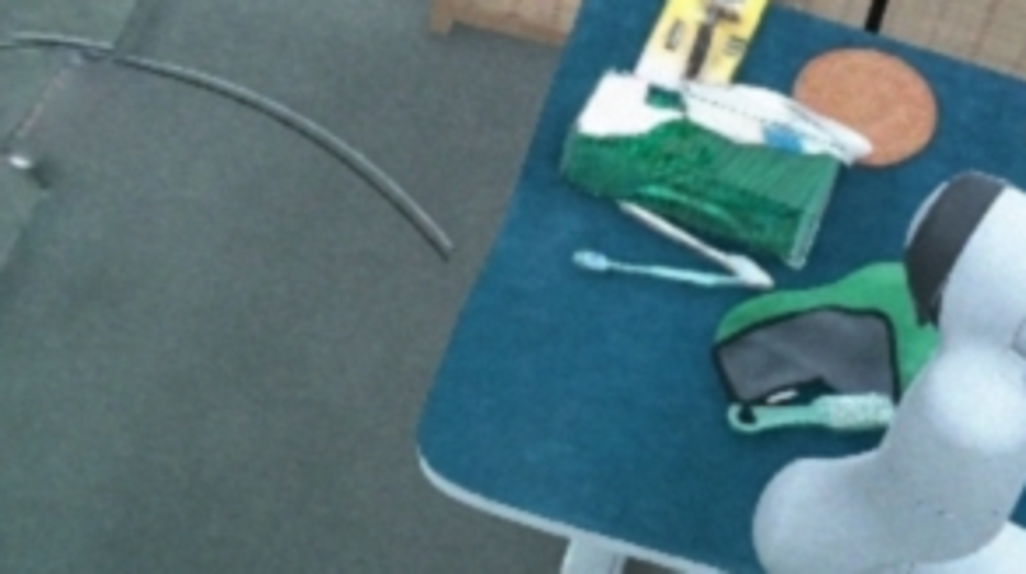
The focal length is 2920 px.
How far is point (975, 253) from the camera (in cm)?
206.8
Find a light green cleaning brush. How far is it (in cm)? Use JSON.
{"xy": [877, 418], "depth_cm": 279.2}
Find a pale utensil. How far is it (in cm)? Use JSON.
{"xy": [684, 274], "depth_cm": 287.3}
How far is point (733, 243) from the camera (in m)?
2.92
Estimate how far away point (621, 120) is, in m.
2.88
